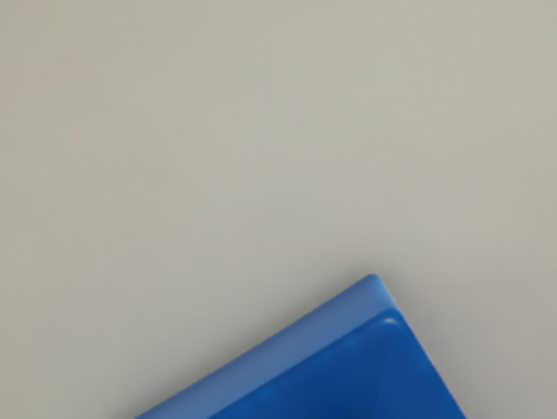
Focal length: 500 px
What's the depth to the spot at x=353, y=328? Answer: 128 millimetres
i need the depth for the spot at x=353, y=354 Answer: 125 millimetres
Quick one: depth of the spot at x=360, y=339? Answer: 125 millimetres
